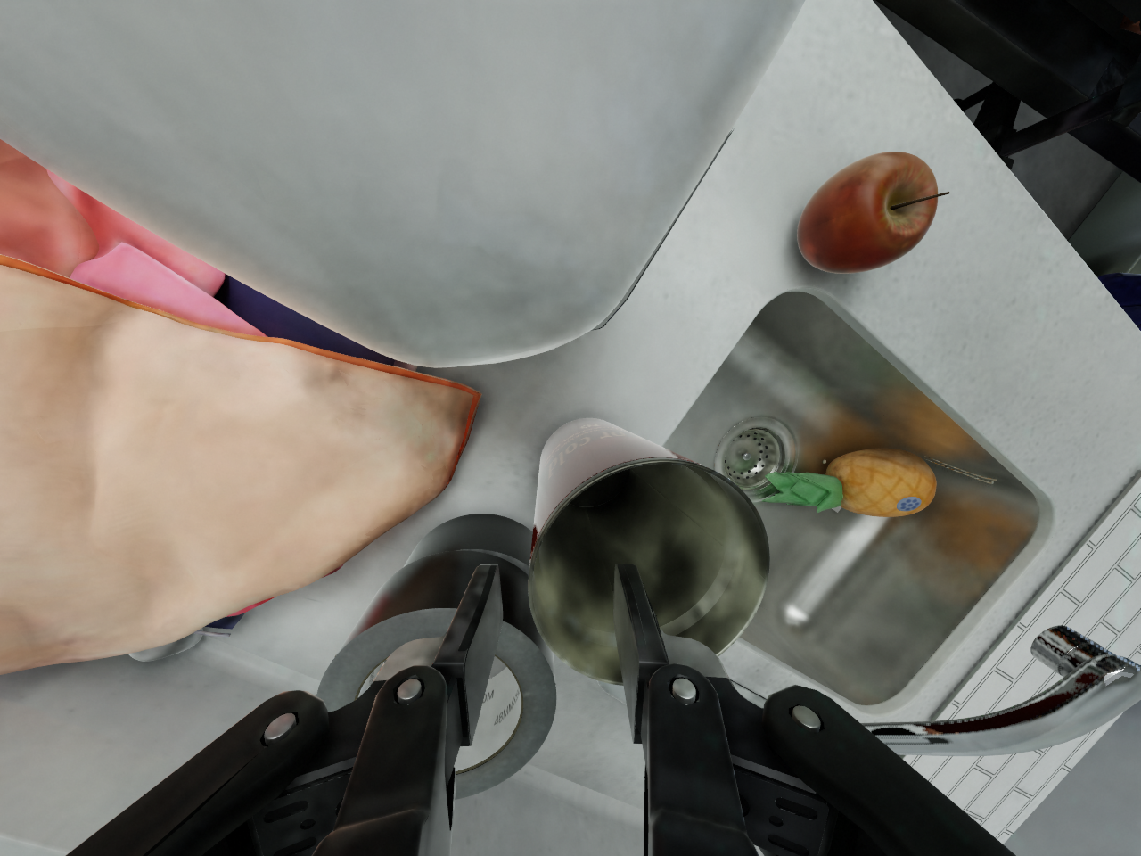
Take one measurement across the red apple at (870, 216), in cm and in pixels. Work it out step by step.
Real size: about 6.3 cm
Edge pixels: (836, 173), (901, 256)
Size in the image = sqrt((901 - 836)^2 + (256 - 173)^2) = 105 px
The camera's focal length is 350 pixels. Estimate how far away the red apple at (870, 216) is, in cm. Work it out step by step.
Distance from the camera = focal length * real size / size in the image = 350 * 6.3 / 105 = 21.0 cm
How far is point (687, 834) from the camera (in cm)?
4.1
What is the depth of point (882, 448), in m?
0.416
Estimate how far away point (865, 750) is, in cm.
5.2
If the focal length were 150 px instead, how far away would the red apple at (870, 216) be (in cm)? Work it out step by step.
Distance from the camera = focal length * real size / size in the image = 150 * 6.3 / 105 = 9.0 cm
